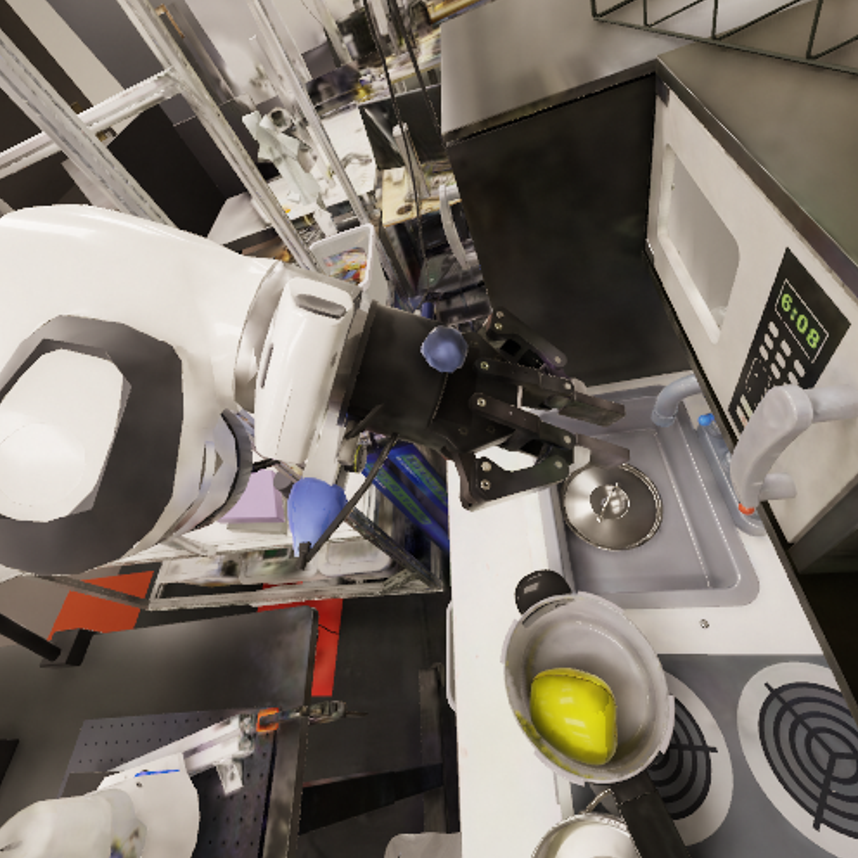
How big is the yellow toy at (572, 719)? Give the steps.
True size: about 6.7 cm
Endpoints: (531, 719), (615, 719)
Size in the image = 615 - 531 = 84 px
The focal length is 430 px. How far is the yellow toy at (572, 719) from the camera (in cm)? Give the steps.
Depth = focal length * true size / size in the image = 430 * 6.7 / 84 = 34.3 cm
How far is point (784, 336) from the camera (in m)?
0.20
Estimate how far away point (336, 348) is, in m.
0.17
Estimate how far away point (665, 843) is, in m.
0.28
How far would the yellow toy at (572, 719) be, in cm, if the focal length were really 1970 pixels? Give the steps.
Depth = focal length * true size / size in the image = 1970 * 6.7 / 84 = 157.1 cm
